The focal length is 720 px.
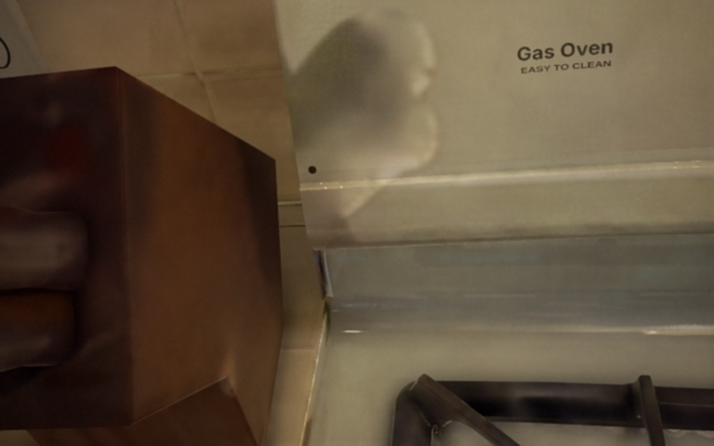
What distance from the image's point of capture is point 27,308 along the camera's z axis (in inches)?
8.42

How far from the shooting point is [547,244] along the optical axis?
16.13 inches

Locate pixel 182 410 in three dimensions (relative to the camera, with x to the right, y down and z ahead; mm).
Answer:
(-85, 92, 352)

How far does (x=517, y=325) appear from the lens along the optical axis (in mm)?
435

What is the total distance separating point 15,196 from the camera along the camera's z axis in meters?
0.244

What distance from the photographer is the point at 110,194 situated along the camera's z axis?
24.0 cm

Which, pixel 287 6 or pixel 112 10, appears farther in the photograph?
pixel 112 10

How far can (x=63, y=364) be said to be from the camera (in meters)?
0.238

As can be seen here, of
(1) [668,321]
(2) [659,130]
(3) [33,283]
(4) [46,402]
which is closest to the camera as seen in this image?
(3) [33,283]

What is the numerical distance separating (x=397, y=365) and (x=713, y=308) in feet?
0.610

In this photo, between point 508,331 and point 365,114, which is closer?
point 365,114

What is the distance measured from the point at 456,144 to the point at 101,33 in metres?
0.262

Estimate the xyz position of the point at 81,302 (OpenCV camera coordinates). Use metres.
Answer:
(-0.092, 0.026, 0.239)

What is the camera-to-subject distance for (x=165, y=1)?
0.436 meters

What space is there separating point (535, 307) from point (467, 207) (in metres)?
0.132

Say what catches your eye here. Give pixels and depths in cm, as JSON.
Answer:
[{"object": "burner grate", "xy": [540, 401], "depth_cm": 38.9}]

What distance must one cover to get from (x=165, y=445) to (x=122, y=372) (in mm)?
157

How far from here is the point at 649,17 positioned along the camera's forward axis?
286 mm
